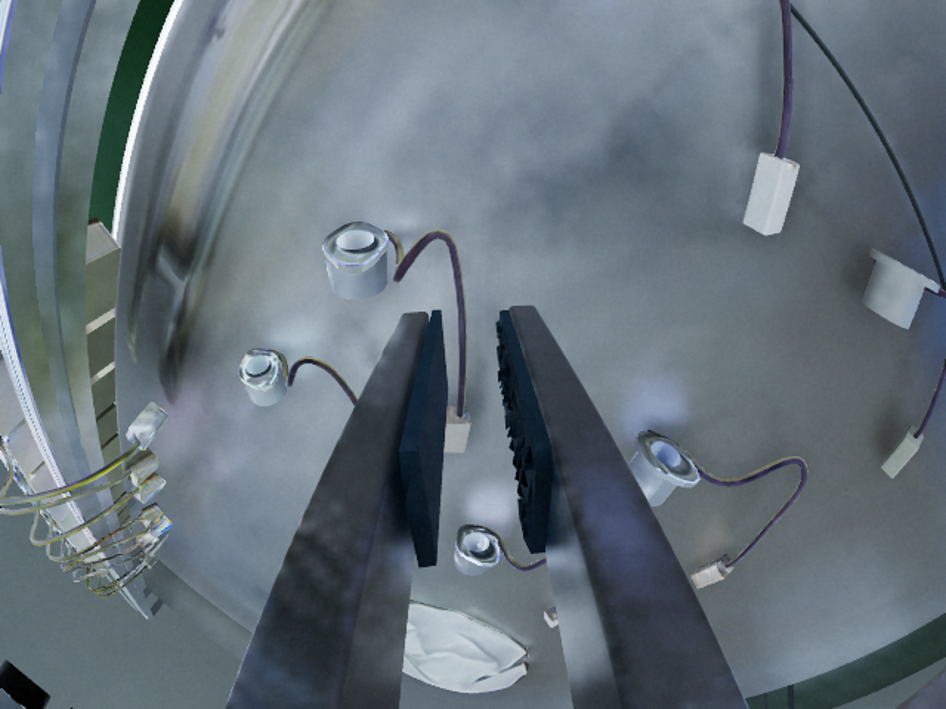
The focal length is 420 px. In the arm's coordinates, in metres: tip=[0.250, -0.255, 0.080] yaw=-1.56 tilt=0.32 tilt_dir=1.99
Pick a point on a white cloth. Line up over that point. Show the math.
White cloth: pixel (438, 649)
Spot straight below the gripper: (518, 262)
Offset right in the image: about -0.067 m
Offset up in the image: about -0.360 m
Image right, in the arm's axes = (cos(yaw), sin(yaw)) = (cos(-1.56), sin(-1.56)) = (0.011, -1.000)
Image up, in the arm's axes = (-sin(yaw), cos(yaw)) = (1.000, 0.011)
Move = offset right * image right + offset up * image up = -0.067 * (0.011, -1.000) + (-0.360) * (1.000, 0.011) = (-0.361, 0.063) m
Target = tip + move = (0.250, -0.255) + (-0.361, 0.063) = (-0.111, -0.192) m
Length of the move = sqrt((-0.361)^2 + 0.063^2) = 0.366 m
Already lined up (within 0.02 m)? 0.366 >= 0.02, so no
